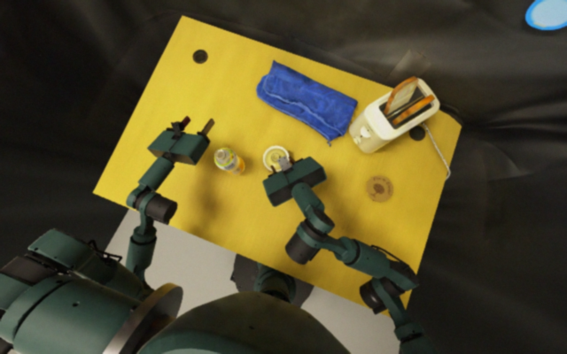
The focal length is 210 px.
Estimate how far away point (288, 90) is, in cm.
76.8
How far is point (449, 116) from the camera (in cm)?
78.4
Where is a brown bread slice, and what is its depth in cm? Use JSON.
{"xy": [395, 103], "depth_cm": 63.2}
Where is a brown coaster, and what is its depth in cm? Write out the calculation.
Pixel: (384, 191)
Edges: (366, 188), (393, 188)
Span in the image = 393 - 366 = 27 px
Real span ~ 9.6 cm
Depth = focal length * real span / span in the image = 210 * 9.6 / 27 = 74.7 cm
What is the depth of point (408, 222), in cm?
74.0
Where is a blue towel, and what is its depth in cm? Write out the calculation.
Pixel: (330, 103)
Edges: (267, 74), (348, 126)
Span in the image = sqrt((348 - 267)**2 + (126 - 74)**2) = 96 px
Real span ~ 34.9 cm
Depth = focal length * real span / span in the image = 210 * 34.9 / 96 = 76.3 cm
